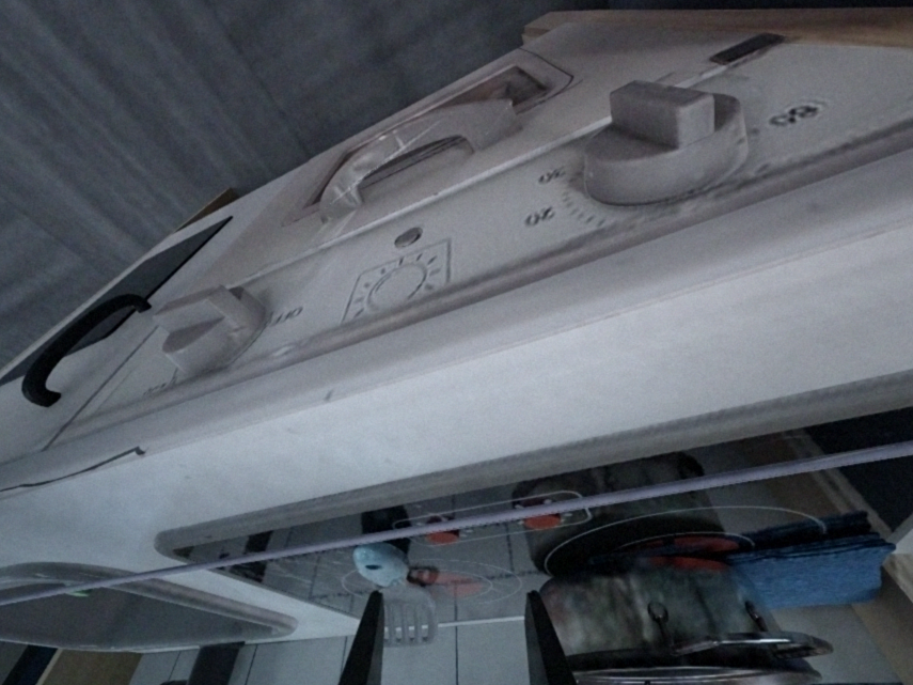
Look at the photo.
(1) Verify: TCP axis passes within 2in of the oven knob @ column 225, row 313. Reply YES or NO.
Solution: NO.
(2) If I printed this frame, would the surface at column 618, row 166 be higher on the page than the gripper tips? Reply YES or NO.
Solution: YES.
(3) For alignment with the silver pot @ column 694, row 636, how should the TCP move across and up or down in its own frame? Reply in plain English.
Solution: Needs 3.1in to the right and 1.4in down to point at the silver pot.
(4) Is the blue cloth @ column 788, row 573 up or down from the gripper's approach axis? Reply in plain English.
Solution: In the gripper frame, pointing straight at the blue cloth @ column 788, row 573 requires the gripper to move down.
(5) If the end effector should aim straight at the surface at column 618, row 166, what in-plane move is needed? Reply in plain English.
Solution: I'd say 1.8in to the right and 4.3in up.
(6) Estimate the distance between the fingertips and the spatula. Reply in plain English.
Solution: 1.6in away.
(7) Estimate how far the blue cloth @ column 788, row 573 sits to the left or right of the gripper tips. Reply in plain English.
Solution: Close to 5.5in to the right.
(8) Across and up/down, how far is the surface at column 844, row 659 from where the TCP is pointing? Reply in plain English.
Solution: Approximately 8.4in to the right and 5.4in down.
